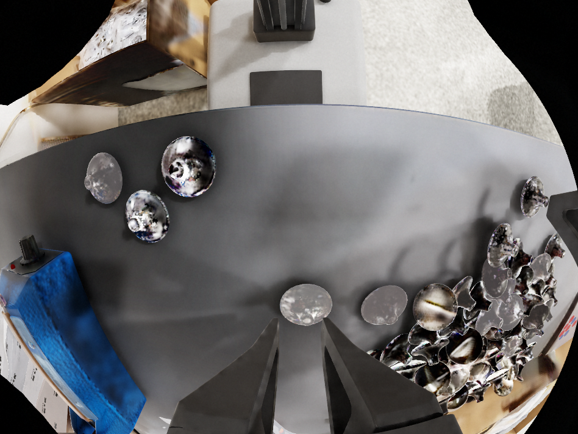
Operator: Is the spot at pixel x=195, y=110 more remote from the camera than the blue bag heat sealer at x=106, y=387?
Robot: yep
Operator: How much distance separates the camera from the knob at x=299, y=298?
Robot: 131mm
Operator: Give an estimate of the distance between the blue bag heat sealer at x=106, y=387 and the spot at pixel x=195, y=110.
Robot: 881mm
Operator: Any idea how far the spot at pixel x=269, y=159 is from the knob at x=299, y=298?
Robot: 76mm
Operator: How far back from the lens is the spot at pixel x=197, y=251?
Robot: 132mm
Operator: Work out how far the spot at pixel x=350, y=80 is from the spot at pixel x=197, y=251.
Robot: 655mm
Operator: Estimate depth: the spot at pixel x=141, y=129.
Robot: 111mm
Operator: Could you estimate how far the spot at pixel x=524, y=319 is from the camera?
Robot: 132mm
